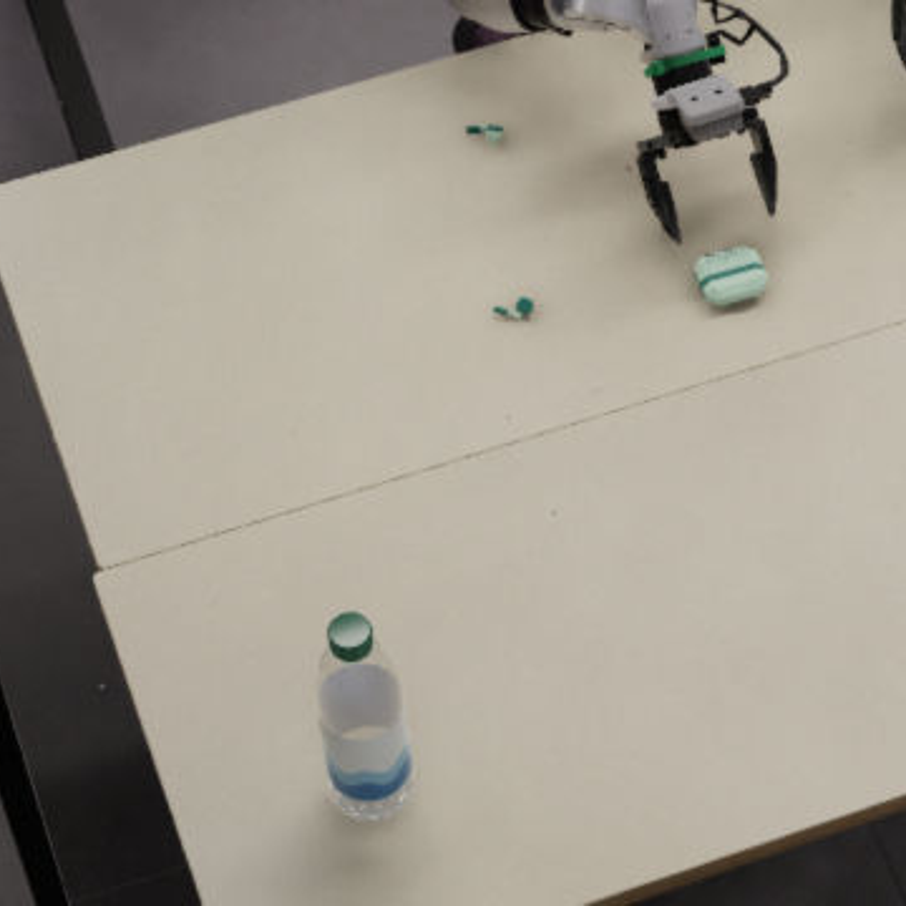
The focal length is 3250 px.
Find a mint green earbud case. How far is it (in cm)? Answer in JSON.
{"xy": [738, 270], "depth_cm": 262.7}
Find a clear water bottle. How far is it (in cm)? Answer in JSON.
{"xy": [366, 748], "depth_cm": 227.3}
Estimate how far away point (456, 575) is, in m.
2.488
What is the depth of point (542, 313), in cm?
263.1
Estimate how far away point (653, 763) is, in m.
2.394
